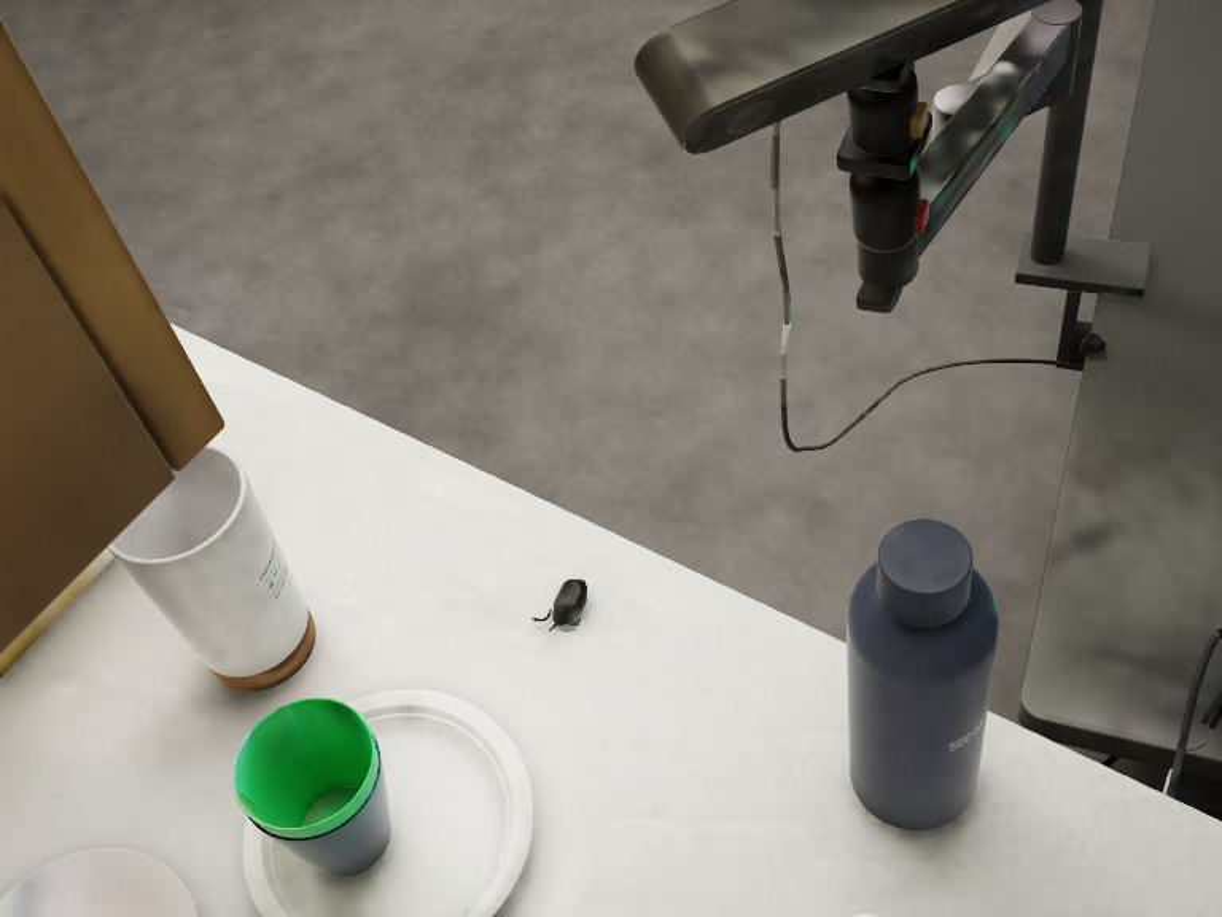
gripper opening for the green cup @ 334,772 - 0.078 m
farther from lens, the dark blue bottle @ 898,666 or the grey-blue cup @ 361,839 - the grey-blue cup
